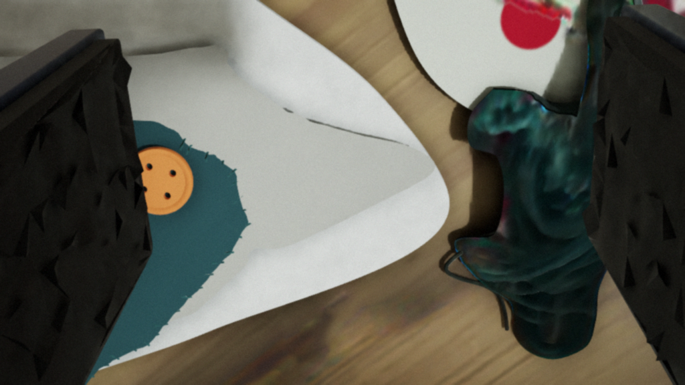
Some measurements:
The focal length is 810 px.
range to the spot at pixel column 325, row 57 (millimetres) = 166
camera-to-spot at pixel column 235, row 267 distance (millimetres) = 169
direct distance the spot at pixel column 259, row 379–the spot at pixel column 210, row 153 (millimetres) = 58
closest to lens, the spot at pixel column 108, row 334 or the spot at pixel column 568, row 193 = spot at pixel column 108, row 334
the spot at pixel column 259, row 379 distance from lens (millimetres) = 188
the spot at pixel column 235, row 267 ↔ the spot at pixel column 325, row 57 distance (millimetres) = 48
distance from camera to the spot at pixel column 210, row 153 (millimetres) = 161
